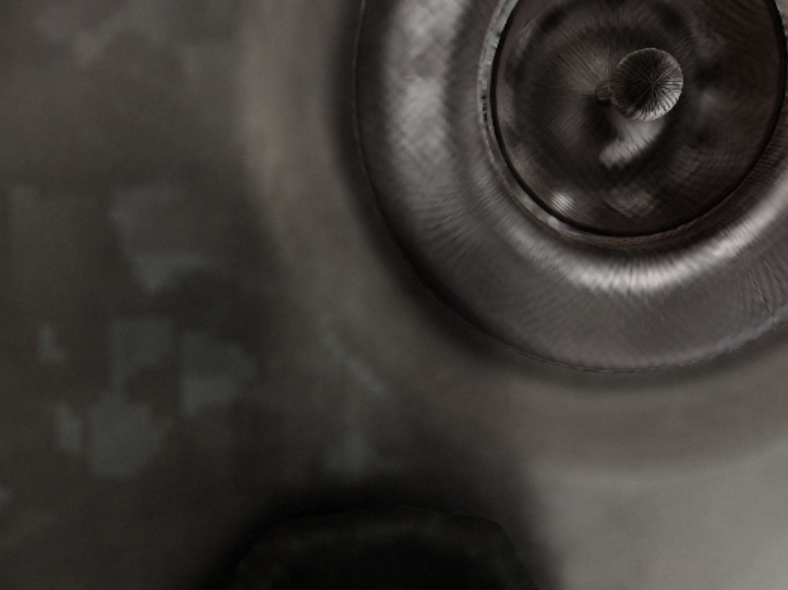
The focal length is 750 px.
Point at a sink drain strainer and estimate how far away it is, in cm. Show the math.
Pixel: (685, 110)
Edges: (509, 15), (768, 144)
Size in the image = sqrt((768 - 509)^2 + (144 - 15)^2) = 289 px
Actual size ≈ 4.8 cm
Distance from the camera = focal length * actual size / size in the image = 750 * 4.8 / 289 = 12.5 cm
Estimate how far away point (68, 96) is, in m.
0.11
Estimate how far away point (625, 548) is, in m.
0.13
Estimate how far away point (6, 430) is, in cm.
12.2
